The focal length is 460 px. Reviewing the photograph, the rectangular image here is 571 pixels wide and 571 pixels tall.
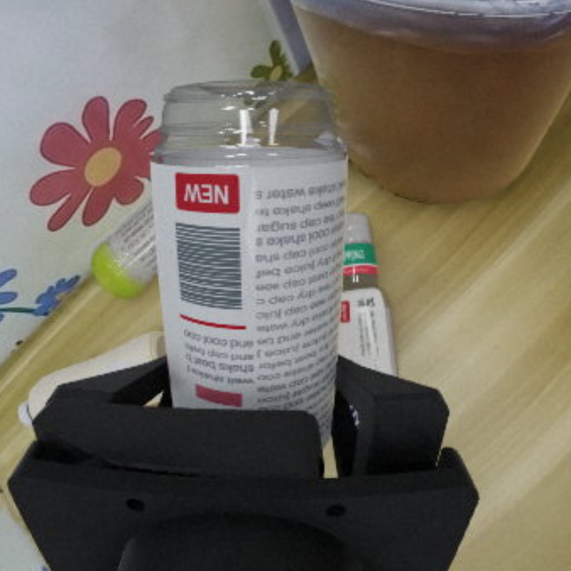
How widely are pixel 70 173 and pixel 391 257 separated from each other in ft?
1.005

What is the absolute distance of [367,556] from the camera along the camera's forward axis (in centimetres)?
9.0

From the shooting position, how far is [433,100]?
9.70 inches

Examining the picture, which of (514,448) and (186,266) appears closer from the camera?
(186,266)

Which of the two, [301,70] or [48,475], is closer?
[48,475]

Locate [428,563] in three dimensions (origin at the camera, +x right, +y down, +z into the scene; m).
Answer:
(0.034, 0.067, 0.092)

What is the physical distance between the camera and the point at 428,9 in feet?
0.537

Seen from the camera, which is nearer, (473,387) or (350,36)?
(350,36)

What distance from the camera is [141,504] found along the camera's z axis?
3.32 inches

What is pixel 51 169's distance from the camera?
1.142 ft

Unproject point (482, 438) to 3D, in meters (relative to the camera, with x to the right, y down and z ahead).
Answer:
(0.176, 0.139, 0.369)

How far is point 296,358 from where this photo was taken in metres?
0.137

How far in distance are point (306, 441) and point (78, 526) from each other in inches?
2.18

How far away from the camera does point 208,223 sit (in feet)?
0.388

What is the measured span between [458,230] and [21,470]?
40.8cm

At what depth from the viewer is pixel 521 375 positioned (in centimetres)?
37.1

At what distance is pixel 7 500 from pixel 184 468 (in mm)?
574

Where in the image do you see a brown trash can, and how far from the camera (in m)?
[419,122], 0.277 m
